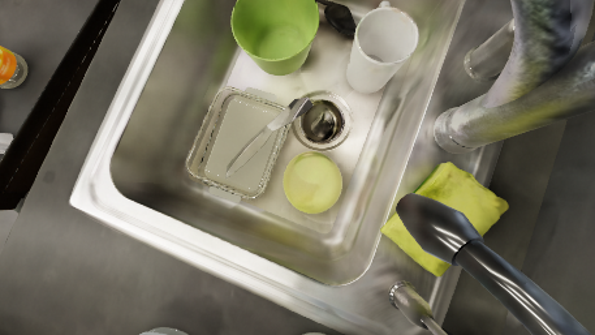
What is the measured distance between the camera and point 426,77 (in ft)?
1.048

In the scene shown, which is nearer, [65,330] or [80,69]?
[65,330]

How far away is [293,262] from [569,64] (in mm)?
302

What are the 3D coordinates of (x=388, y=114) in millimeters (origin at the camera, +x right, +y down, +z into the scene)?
(169, -98, 402)

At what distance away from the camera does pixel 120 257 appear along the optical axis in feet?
0.899

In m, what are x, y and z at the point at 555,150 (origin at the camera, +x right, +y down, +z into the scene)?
(0.313, -0.020, 0.266)

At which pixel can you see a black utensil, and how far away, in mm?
[339, 21], 424 mm

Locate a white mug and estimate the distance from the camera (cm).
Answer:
(391, 48), 38.0 cm

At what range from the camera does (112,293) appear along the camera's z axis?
26.9cm

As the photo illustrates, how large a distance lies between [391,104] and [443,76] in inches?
4.92

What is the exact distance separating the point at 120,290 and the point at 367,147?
42.6cm

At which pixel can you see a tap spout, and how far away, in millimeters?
[557,31], 126 millimeters

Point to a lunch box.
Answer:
(237,121)

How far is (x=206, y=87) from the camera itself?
417 mm

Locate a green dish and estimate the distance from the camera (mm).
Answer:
(272, 37), 432 mm

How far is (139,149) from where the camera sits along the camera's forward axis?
32.8cm

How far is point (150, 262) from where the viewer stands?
0.272 m

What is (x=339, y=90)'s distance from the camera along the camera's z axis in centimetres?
42.5

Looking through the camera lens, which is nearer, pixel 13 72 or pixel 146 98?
pixel 146 98

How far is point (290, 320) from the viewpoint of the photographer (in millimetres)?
257

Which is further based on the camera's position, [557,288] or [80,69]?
[80,69]

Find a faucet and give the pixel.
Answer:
(572, 84)

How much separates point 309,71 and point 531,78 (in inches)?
13.20
